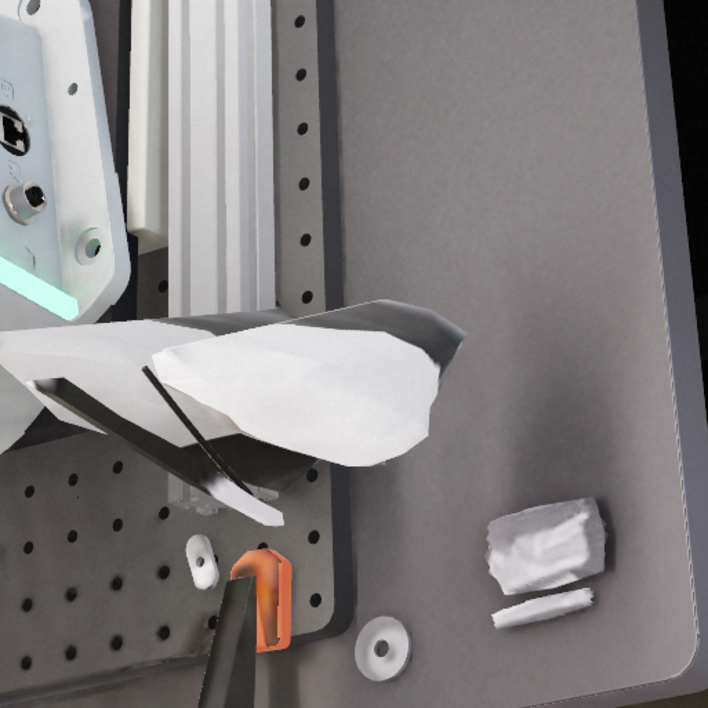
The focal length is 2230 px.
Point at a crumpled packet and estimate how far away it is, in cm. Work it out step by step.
Location: (573, 551)
Opposite edges: (536, 506), (556, 586)
Span in pixels = √((556 - 536)² + (586 - 506)²) = 82 px
Physical span ≈ 3.1 cm
Distance from the camera = focal length × physical span / span in pixels = 2230 × 3.1 / 82 = 84.3 cm
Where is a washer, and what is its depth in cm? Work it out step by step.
Location: (382, 625)
Opposite edges: (382, 617), (382, 681)
Span in pixels = 681 - 617 = 64 px
Physical span ≈ 2.5 cm
Distance from the camera = focal length × physical span / span in pixels = 2230 × 2.5 / 64 = 87.1 cm
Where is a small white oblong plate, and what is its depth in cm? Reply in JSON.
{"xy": [200, 547], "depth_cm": 90.1}
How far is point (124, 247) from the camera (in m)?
0.930
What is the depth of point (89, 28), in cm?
97.5
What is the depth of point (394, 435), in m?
0.732
